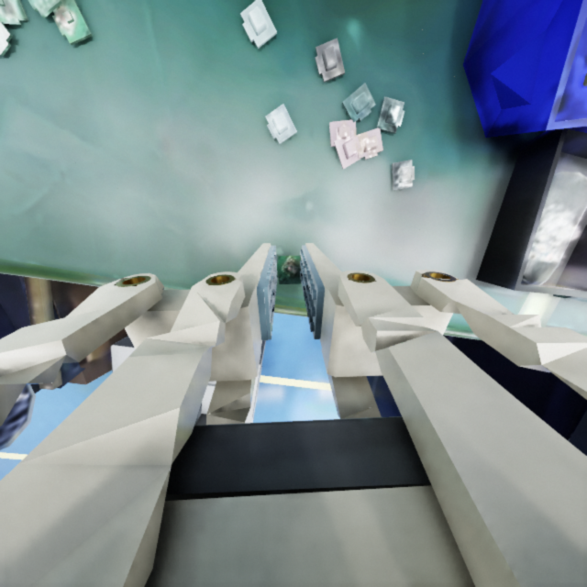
From the viewpoint of this photo, the surface at column 153, row 46 is 10.1 cm away.
The small circuit board seen at column 62, row 14 sits 9.4 cm from the camera.
The camera depth at the surface at column 363, row 256 is 13.5 cm.
The actual distance between the surface at column 551, row 382 and the small circuit board seen at column 62, row 14 is close to 60.8 cm.
